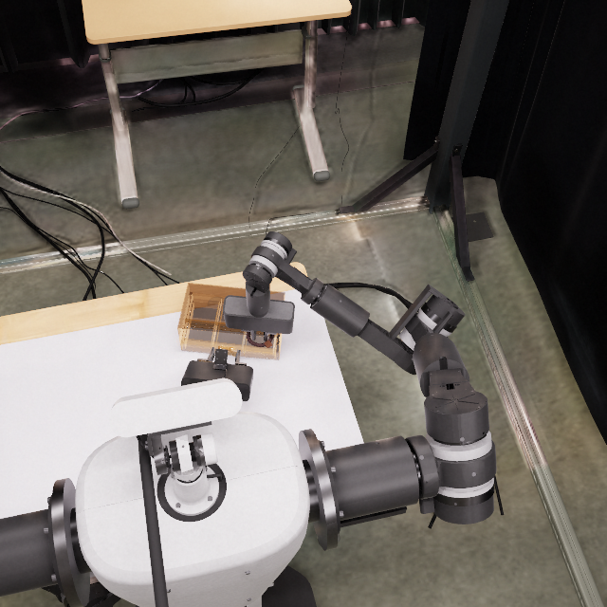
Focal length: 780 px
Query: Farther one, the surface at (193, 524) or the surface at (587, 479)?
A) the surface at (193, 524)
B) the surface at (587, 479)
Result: B) the surface at (587, 479)
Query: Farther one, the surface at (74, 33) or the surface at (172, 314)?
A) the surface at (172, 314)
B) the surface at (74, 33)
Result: B) the surface at (74, 33)
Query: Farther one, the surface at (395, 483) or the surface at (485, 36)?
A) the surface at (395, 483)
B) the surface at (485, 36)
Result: B) the surface at (485, 36)
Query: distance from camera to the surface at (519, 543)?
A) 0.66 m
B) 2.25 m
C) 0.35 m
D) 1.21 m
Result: B) 2.25 m
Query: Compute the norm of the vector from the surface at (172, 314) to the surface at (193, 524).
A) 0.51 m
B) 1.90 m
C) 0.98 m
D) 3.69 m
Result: C) 0.98 m
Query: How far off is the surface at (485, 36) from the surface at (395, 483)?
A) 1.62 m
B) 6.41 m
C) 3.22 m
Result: A) 1.62 m
